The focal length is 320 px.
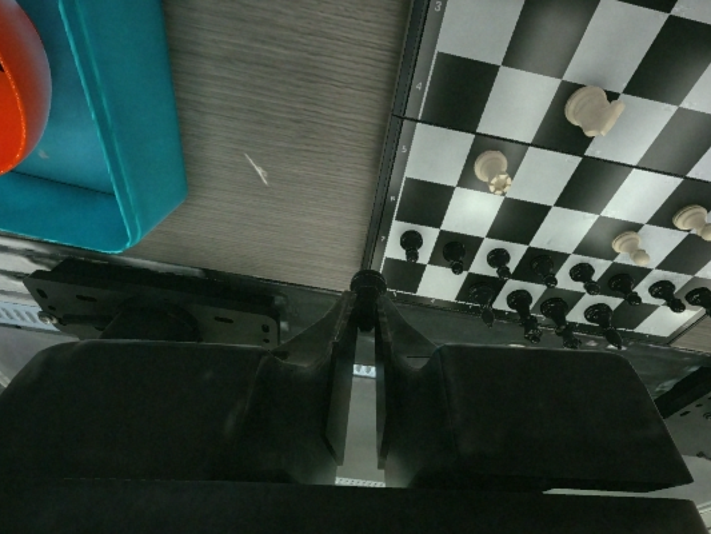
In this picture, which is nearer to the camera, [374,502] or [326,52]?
[374,502]

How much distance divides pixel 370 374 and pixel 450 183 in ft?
0.831

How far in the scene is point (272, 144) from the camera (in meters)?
0.208

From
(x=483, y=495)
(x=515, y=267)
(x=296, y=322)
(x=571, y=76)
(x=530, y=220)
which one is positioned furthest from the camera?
(x=296, y=322)

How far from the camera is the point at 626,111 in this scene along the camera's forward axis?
156 millimetres

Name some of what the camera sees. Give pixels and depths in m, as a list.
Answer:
- black chess bishop (479,290): 0.236 m
- black chess pawn (451,251): 0.215 m

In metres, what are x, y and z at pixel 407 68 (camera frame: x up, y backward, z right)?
(0.098, -0.157, 0.026)

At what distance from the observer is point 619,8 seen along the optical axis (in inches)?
5.19

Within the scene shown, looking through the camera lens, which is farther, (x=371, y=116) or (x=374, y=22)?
(x=371, y=116)

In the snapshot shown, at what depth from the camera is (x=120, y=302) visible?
278 mm

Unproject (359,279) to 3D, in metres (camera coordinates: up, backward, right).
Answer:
(-0.006, -0.148, 0.002)

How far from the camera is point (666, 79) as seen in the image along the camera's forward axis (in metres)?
0.145

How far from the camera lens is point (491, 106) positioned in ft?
0.533

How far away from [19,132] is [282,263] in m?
0.163

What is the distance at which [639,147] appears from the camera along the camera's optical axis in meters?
0.166

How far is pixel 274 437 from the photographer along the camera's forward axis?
40 millimetres

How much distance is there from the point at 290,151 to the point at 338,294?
0.417ft
